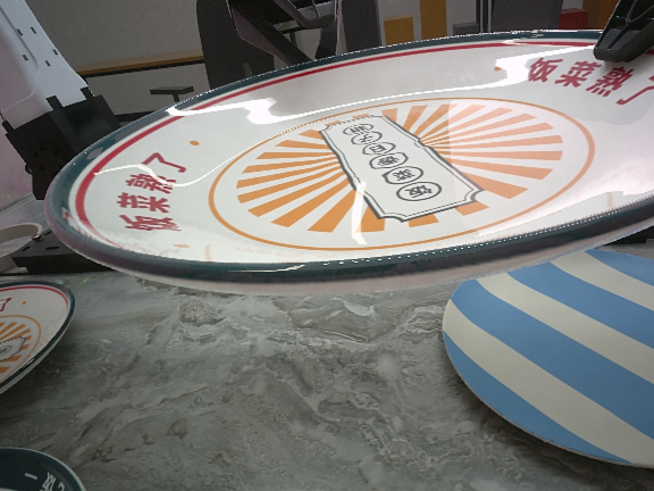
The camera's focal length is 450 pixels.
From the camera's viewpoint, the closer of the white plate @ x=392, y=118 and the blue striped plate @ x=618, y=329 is the white plate.
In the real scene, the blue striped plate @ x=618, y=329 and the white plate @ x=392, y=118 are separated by two hundred twenty-six millimetres, point to point.
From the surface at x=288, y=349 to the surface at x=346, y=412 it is seventy-eight millimetres.
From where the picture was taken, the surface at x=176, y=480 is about two hundred sixty-four millimetres away.
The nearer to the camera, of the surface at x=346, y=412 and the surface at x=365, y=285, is the surface at x=365, y=285.
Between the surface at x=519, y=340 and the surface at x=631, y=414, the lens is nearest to the surface at x=631, y=414.
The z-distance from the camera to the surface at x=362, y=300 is three hundred eighty millimetres.
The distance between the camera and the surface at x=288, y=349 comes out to three hundred forty-three millimetres.
